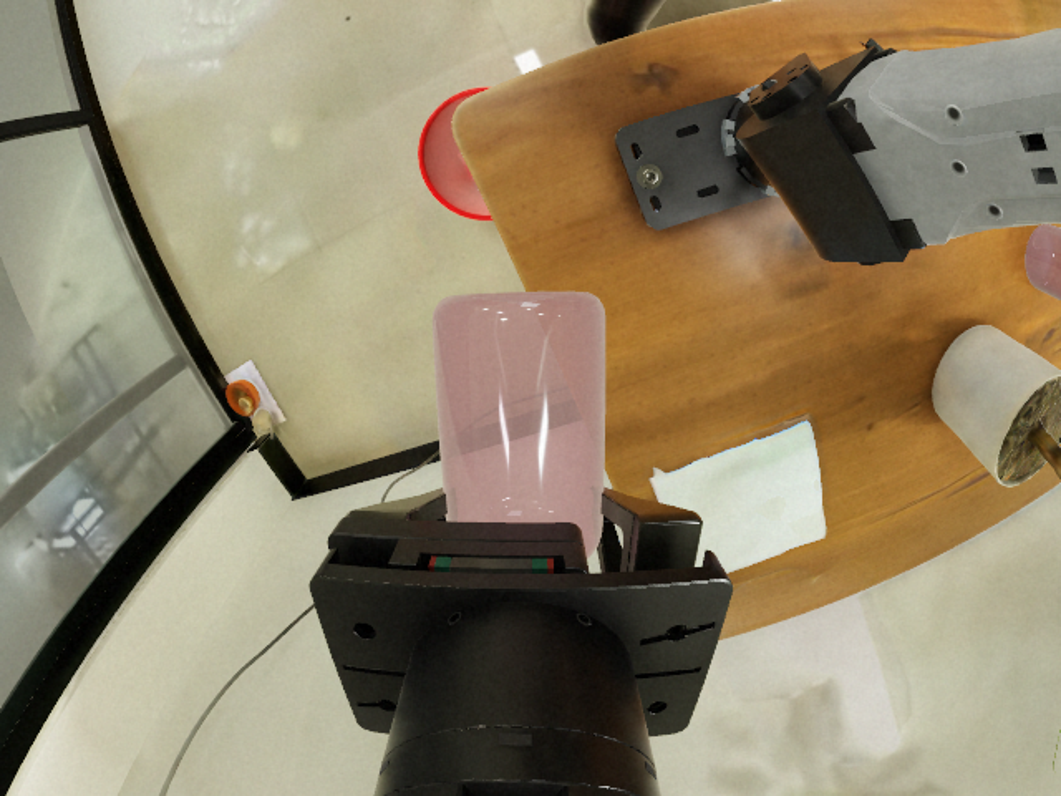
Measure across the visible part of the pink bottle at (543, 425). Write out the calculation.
Physical size ≈ 5.9 cm
Edge pixels: (438, 425), (605, 425)
Apparent size = 605 - 438 = 167 px
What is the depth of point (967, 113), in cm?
7.3
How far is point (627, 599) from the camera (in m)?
0.098
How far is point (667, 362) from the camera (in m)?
0.339
